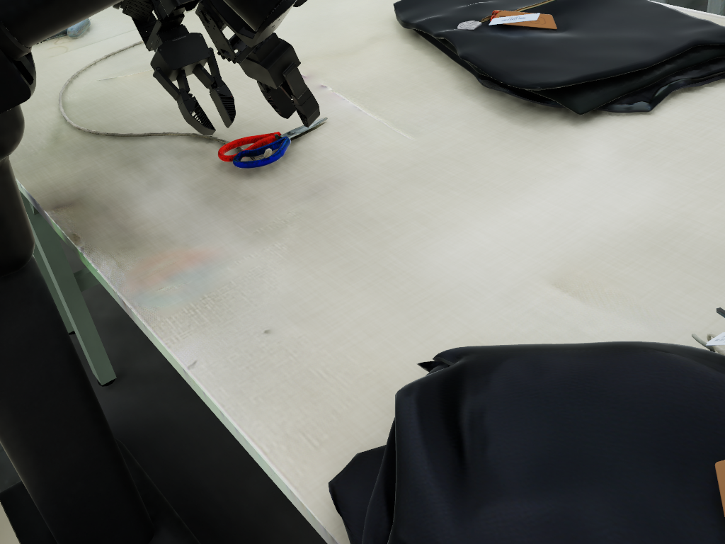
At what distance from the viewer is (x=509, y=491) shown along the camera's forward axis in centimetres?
57.0

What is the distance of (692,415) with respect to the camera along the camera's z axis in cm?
60.1

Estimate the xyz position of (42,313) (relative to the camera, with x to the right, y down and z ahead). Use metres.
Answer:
(-0.417, 0.054, 1.044)

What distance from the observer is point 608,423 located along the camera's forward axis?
60.4cm

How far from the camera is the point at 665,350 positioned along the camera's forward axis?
665mm

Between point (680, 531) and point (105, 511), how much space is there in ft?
3.132

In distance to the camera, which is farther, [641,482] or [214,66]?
[214,66]

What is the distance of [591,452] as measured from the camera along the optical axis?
0.588m

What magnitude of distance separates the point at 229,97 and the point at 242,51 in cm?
17.9

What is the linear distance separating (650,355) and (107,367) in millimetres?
1611

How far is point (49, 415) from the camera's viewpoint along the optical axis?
1111 millimetres

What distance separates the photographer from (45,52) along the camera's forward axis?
5.925 ft

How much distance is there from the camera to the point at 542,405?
24.67 inches

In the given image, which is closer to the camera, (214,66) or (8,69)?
(8,69)

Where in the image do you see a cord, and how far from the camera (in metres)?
(60, 101), 1.532 metres

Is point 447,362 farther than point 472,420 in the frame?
Yes

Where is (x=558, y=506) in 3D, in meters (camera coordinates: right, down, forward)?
(0.136, 0.162, 0.555)

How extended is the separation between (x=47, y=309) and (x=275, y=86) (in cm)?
44.3
